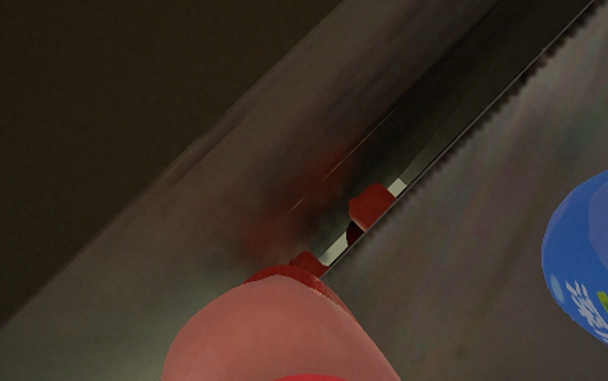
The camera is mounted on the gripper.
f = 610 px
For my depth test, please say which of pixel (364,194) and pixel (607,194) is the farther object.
Pixel (364,194) sits farther back.

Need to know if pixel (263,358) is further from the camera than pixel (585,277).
no

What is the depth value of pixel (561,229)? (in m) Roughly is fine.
Maybe 0.26 meters.

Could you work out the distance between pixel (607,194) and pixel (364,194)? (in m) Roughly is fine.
approx 0.17 meters

